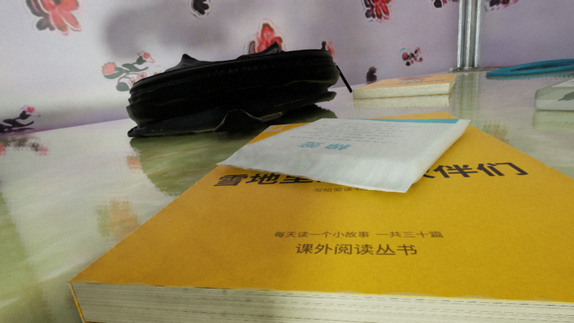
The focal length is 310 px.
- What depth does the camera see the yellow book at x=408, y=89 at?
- 47.0 cm
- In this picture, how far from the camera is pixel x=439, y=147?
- 13.1 cm
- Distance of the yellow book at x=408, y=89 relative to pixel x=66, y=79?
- 64.7 cm
